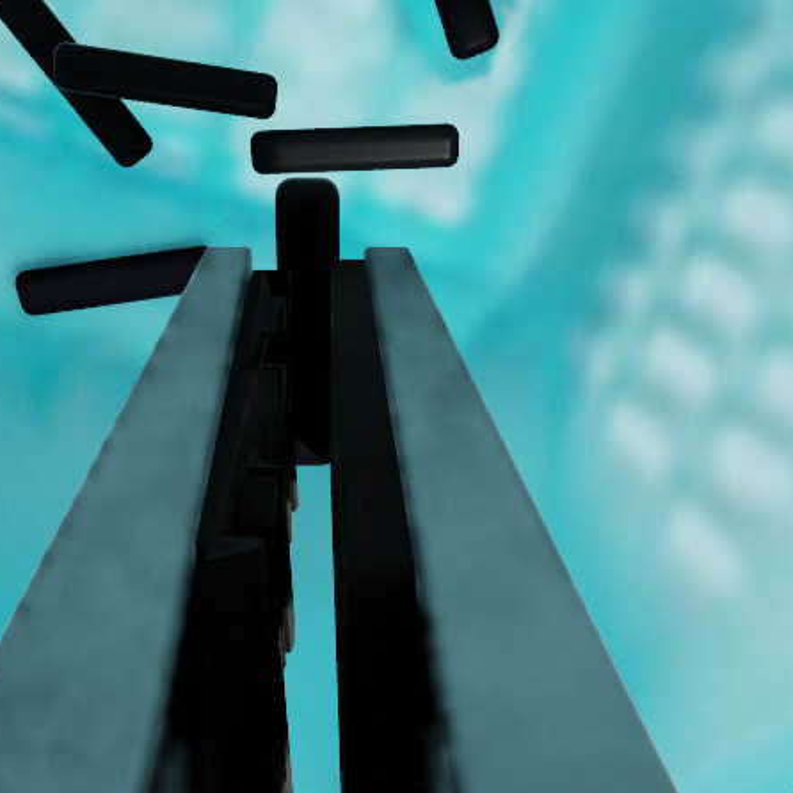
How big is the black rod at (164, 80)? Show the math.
Physical size ~ 2.6 cm
Edges: (53, 64), (277, 98)
Size in the image = sqrt((277 - 53)**2 + (98 - 64)**2) = 227 px
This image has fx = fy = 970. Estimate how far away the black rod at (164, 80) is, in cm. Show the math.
Distance = focal length * physical size / size in the image = 970 * 2.6 / 227 = 11.1 cm
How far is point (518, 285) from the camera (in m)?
0.133
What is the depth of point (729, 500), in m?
0.099
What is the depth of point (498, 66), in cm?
11.9
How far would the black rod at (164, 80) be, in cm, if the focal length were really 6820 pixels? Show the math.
Distance = focal length * physical size / size in the image = 6820 * 2.6 / 227 = 78.1 cm
